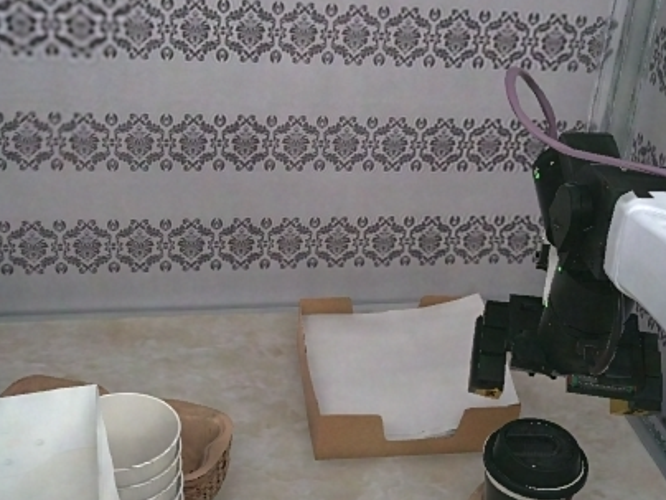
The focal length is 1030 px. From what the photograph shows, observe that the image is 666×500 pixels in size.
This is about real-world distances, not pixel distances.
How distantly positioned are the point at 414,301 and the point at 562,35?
0.39 meters

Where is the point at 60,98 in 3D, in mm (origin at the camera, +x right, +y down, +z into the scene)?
(-296, -166, 1132)

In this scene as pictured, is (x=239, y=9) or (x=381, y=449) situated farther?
(x=239, y=9)

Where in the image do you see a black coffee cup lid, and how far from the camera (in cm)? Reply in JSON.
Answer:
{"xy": [525, 452], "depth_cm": 86.2}

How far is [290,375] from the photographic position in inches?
45.17

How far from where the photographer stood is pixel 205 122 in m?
1.17

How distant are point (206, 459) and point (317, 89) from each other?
0.47 metres

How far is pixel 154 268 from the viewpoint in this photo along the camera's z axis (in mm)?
1251

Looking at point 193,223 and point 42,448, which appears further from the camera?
point 193,223

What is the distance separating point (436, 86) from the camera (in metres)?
1.20

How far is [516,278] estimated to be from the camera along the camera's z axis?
134.8cm

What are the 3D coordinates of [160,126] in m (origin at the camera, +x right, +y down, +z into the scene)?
(-0.194, -0.140, 1.166)

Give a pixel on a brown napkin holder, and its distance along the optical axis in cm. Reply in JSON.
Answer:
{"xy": [353, 441], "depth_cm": 102.2}

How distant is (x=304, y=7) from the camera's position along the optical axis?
3.693 ft

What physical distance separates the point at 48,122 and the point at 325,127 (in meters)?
0.31

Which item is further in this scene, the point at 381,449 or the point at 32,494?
the point at 381,449

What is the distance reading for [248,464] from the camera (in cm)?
101.8

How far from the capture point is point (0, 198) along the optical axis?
1.18 meters

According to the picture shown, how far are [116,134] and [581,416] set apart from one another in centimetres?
60.2
